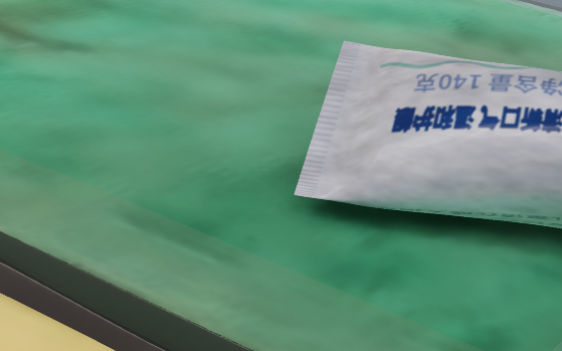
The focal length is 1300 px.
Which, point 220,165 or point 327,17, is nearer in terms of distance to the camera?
point 220,165

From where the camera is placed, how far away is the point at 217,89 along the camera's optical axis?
0.373m

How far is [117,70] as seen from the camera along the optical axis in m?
0.380

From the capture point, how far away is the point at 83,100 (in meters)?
0.356

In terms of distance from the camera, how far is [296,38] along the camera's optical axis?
42.4cm

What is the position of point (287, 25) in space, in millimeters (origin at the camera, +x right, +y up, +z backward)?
(2, 50, -437)

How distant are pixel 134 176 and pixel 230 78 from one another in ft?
0.260

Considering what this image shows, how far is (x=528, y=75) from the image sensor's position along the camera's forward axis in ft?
0.985

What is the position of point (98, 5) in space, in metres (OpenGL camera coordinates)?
(-0.062, 0.058, -0.440)

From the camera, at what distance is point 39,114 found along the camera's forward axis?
34.3 cm

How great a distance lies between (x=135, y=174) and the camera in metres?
0.312

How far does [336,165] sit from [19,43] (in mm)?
136

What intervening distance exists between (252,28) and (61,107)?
0.100 m

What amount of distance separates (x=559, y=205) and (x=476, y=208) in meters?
0.018

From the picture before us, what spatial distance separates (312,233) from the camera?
29.0cm

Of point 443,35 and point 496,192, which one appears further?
point 443,35

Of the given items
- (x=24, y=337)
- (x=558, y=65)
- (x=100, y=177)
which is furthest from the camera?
(x=558, y=65)
